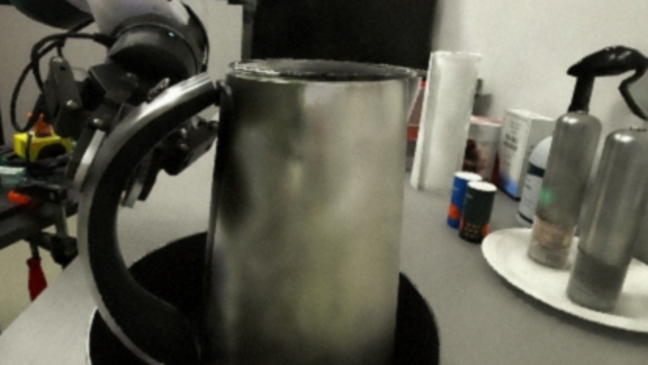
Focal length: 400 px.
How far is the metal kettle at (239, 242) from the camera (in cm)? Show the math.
Actual size: about 19.0 cm
Edge pixels: (76, 226), (400, 259)
Size in pixels = sqrt((400 - 76)^2 + (259 - 226)^2) = 326 px
Depth = focal length * actual size / size in pixels = 400 * 19.0 / 326 = 23.3 cm
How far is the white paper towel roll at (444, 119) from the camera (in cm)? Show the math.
Actual size: about 27.9 cm
Edge pixels: (433, 192), (456, 51)
Size in pixels = sqrt((456 - 433)^2 + (192 - 51)^2) = 143 px
Depth = focal length * actual size / size in pixels = 400 * 27.9 / 143 = 78.0 cm
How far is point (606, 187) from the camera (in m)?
0.443
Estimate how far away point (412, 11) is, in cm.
142.8
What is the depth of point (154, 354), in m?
0.260
